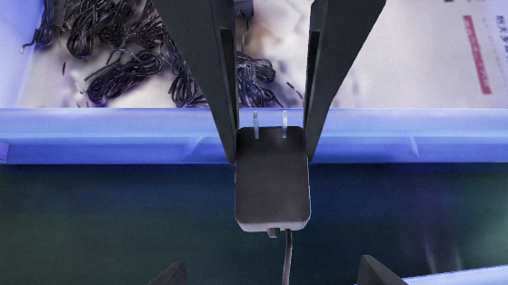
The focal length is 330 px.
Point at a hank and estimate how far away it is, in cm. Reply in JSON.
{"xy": [129, 71], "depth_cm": 34.6}
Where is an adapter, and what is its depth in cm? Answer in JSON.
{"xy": [262, 160], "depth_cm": 15.0}
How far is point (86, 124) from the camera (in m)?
0.242
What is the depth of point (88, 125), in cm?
24.2
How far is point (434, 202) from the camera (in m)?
0.324
